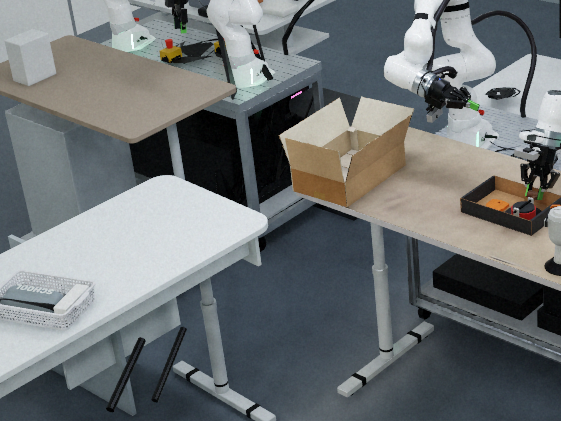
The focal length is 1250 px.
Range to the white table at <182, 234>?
4.33 m
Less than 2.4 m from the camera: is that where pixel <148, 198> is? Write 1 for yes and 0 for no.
0
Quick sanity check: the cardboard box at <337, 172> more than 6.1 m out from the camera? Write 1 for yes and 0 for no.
0
